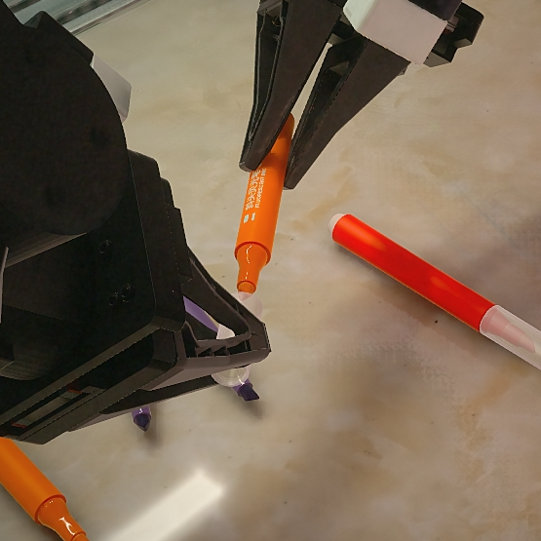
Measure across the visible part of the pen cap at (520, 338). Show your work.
Real size ≈ 1.5 cm
Opposite edges: (512, 352), (530, 324)
Size in pixels = sqrt((530 - 512)^2 + (352 - 324)^2) = 33 px
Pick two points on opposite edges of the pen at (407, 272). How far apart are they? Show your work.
Real size ≈ 1.5 cm
Opposite edges: (401, 282), (417, 256)
Size in pixels = sqrt((417 - 401)^2 + (282 - 256)^2) = 31 px
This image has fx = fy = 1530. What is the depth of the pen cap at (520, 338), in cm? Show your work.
Distance = focal length * real size / size in pixels = 1530 * 1.5 / 33 = 69.5 cm
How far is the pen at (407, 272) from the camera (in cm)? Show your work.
Distance = focal length * real size / size in pixels = 1530 * 1.5 / 31 = 74.0 cm
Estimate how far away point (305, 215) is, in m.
0.767
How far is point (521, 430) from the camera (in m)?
0.659
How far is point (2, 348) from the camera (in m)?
0.470
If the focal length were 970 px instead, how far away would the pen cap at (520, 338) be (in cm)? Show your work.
Distance = focal length * real size / size in pixels = 970 * 1.5 / 33 = 44.1 cm
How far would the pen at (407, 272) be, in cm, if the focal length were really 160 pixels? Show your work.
Distance = focal length * real size / size in pixels = 160 * 1.5 / 31 = 7.7 cm
